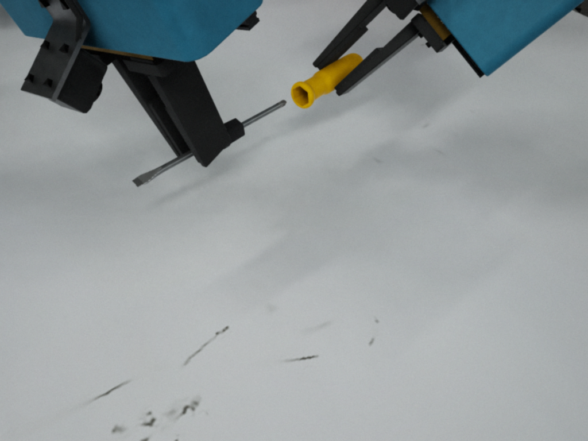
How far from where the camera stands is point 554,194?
423 mm

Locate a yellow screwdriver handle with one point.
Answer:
(304, 90)

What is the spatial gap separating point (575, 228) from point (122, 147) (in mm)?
378

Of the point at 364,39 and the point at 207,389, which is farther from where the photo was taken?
the point at 364,39

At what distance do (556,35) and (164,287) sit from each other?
2.163 ft

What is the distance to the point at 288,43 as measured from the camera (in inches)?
21.65

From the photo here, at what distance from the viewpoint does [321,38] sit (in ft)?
1.870

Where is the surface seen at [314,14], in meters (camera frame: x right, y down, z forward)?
(0.027, -0.265, 0.614)

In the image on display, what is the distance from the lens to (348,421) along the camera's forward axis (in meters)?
0.260

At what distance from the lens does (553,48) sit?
0.643 metres

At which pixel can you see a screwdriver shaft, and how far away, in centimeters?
(236, 127), 29.3 centimeters

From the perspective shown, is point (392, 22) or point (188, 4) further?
point (392, 22)

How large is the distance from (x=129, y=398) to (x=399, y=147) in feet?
1.013

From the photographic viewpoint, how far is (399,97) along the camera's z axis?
501 millimetres

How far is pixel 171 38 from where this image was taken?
0.172 m

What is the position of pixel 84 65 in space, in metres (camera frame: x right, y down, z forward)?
(-0.089, -0.066, 0.204)

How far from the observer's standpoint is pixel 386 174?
0.411 meters

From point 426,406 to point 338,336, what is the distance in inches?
2.50

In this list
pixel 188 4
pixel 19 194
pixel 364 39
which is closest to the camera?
pixel 188 4
